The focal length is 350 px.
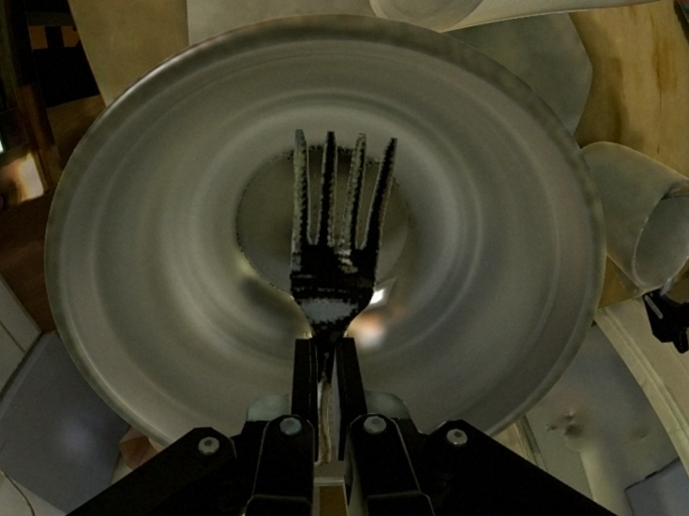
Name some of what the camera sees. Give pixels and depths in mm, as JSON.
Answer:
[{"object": "black bar clamp", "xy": [666, 319], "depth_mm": 303}, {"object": "fork", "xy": [342, 277], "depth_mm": 105}, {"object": "spoon", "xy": [669, 195], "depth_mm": 139}]

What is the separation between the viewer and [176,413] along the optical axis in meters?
0.185

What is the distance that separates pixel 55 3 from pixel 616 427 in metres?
2.249

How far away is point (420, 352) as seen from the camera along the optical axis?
10.07 inches

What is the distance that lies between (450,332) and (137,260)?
217 mm

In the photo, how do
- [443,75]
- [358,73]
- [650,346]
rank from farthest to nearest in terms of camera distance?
[650,346] > [358,73] > [443,75]

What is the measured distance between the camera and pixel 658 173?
15.0cm

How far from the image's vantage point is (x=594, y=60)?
0.630ft

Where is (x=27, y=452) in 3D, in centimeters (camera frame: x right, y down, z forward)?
(-147.9, 88.0, 93.7)

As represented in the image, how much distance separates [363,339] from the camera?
0.915 feet

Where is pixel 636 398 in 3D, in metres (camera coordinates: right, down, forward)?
(1.496, 0.633, 1.212)

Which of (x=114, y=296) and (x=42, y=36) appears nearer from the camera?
(x=114, y=296)

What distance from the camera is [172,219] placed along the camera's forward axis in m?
0.197

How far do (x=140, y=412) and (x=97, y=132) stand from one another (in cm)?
15.8

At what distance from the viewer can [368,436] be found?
0.070m

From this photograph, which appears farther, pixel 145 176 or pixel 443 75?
pixel 145 176

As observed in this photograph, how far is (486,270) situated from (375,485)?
0.188m

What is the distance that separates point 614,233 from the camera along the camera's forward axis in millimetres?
178
